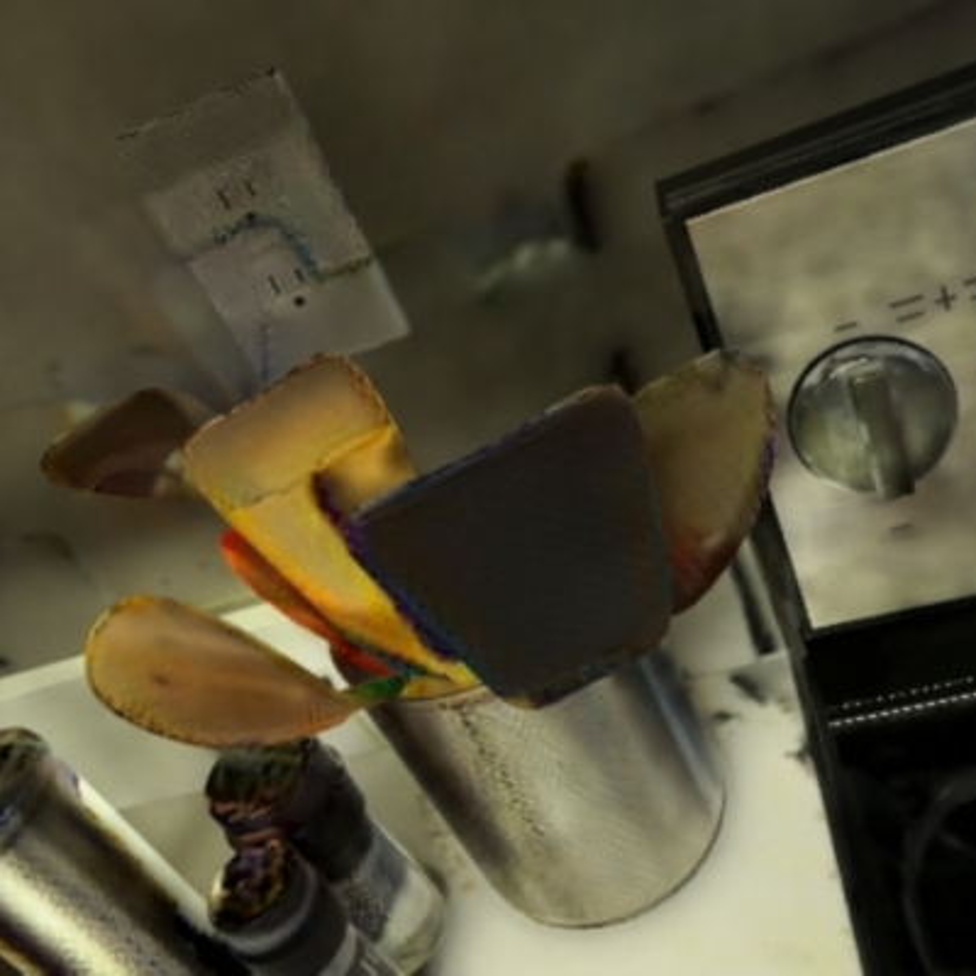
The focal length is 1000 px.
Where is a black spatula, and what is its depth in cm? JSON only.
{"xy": [538, 579], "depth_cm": 28.5}
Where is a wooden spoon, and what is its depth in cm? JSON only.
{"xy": [211, 669], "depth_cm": 31.8}
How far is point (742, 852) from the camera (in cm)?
44.3
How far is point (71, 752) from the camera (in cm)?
60.5
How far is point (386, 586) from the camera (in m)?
0.268
